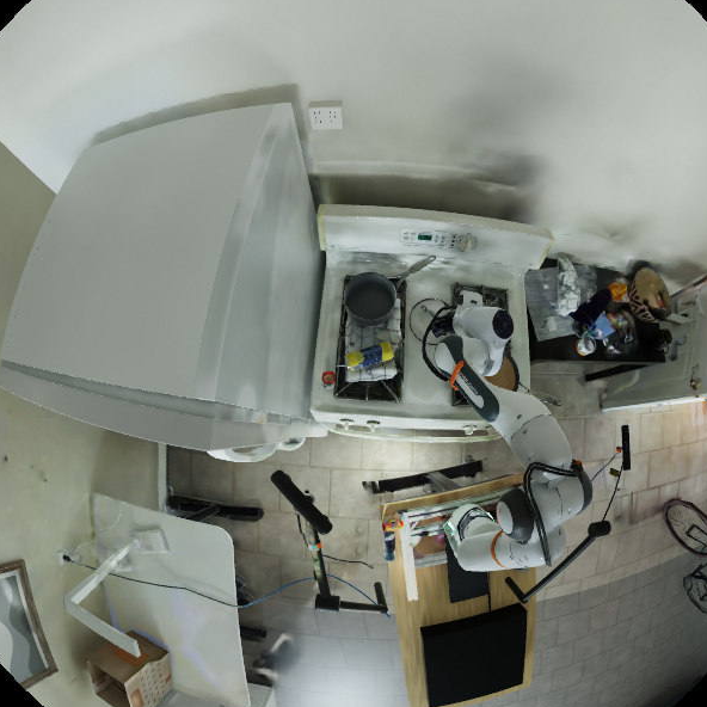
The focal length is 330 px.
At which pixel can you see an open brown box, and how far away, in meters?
(159, 659), 0.880 meters

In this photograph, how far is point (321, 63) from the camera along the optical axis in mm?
576

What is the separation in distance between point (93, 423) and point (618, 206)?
5.524 feet

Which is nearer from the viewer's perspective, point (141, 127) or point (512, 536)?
point (512, 536)

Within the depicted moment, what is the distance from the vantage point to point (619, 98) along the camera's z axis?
47.3 centimetres

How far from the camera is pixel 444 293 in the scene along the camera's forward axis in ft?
3.719

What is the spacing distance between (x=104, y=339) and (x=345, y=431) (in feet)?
2.832

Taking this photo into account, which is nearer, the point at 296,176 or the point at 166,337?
the point at 166,337

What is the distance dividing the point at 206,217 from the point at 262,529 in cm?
188.1

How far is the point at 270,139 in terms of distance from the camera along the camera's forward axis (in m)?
0.567

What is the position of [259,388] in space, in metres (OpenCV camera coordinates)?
(-0.191, 0.072, 0.649)

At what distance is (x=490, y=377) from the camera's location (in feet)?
3.253

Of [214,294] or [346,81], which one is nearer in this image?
[214,294]

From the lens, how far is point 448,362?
0.736m

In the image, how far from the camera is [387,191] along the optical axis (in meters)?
1.069

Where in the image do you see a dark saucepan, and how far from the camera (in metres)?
(374, 308), 1.085 metres

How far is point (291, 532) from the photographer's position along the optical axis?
1796 mm

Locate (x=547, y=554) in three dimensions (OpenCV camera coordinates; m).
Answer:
(0.373, 0.392, 0.476)

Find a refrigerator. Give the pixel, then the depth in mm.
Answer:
(210, 420), 441 mm

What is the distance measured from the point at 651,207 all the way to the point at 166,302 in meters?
1.593
